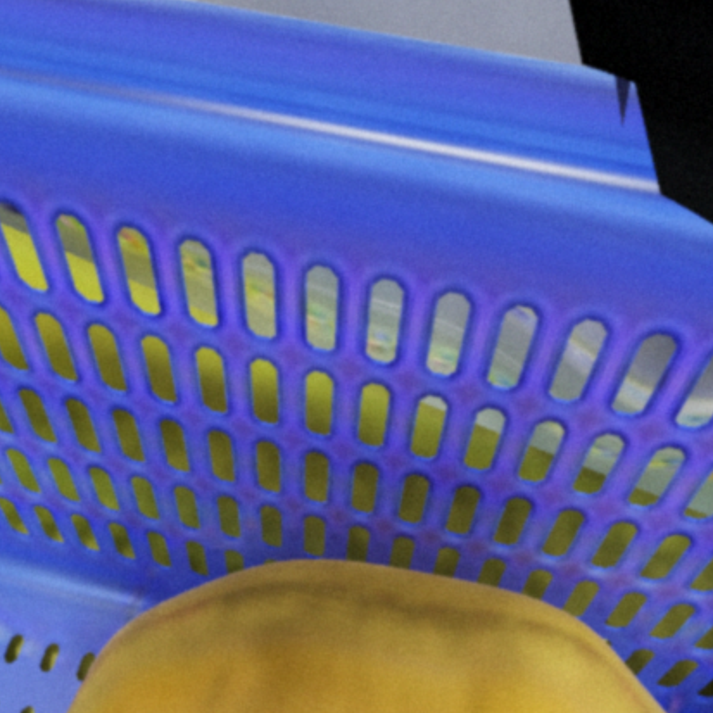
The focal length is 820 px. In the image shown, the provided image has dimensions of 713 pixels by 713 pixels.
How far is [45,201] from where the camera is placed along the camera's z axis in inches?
3.43

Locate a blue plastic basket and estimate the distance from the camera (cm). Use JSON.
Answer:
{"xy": [542, 216], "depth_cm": 7.4}

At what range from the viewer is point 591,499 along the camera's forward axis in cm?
10.3

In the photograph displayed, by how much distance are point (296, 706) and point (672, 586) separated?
0.056 m

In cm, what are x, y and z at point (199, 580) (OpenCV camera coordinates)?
(-2.9, 4.1, 14.8)

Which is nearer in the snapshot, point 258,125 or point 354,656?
point 258,125

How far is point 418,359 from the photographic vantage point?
0.301 feet

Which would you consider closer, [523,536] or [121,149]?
[121,149]

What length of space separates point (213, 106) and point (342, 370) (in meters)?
0.034

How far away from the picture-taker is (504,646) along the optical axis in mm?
104

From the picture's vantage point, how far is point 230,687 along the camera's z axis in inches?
3.87

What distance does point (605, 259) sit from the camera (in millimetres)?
76

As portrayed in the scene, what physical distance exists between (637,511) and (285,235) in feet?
0.187

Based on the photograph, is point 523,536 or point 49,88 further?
point 523,536

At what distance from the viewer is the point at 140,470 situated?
0.406ft

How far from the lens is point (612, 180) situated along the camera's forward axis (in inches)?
2.80

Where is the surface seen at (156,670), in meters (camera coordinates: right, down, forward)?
(-0.027, 0.042, 0.108)

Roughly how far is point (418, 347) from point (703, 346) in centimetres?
2.9
